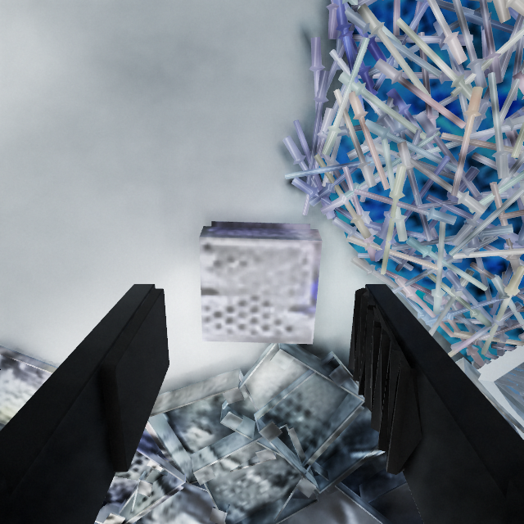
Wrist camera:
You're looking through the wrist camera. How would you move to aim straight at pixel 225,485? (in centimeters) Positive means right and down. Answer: (-1.6, +9.0)
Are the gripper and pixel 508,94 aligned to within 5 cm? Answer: Nope
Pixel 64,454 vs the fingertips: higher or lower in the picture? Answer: Lower
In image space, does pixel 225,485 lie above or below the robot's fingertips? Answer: Below
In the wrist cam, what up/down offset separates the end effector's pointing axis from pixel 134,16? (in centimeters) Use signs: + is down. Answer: -9.2
